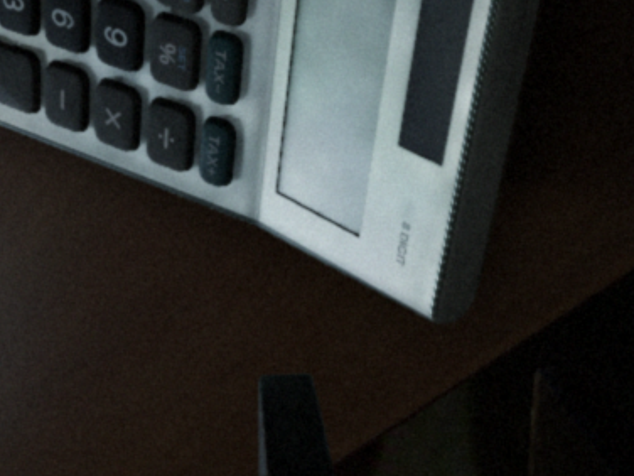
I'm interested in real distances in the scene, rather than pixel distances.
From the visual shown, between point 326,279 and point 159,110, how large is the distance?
0.178 ft

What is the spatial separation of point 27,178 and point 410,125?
0.403ft

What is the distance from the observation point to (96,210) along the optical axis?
302mm

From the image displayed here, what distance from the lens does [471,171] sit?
0.220 meters

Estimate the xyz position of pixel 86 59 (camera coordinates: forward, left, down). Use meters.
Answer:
(0.265, 0.050, -0.039)

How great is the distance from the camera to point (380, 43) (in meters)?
0.224

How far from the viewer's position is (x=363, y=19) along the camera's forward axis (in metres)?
0.224

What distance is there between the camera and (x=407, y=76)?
22.1 centimetres

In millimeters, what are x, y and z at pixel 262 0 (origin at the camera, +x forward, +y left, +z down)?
(237, 11, -45)

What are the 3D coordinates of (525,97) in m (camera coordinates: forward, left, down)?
(0.238, -0.039, -0.027)

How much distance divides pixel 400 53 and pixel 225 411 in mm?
125

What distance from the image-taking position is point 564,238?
0.247m

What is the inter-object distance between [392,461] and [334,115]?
636 mm

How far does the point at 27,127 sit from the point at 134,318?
58 millimetres

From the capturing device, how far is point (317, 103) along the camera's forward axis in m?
0.239

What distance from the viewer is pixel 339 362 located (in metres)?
0.287

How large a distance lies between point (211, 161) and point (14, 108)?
0.056 metres

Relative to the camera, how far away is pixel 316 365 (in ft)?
0.954
